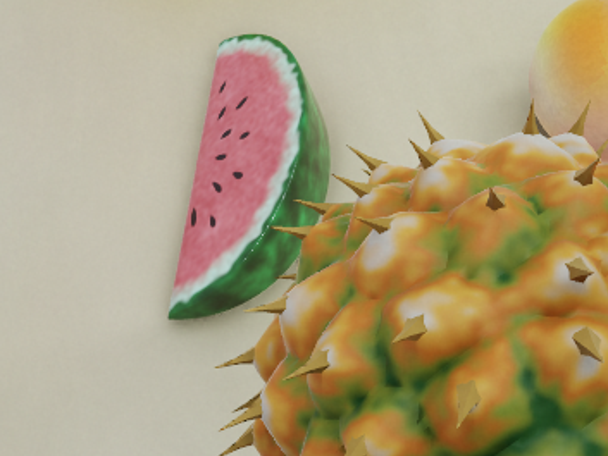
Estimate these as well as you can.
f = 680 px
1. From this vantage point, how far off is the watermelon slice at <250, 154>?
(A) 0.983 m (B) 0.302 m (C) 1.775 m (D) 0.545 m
B
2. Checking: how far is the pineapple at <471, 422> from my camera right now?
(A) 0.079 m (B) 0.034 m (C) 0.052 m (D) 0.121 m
A
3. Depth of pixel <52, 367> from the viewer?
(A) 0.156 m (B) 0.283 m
B
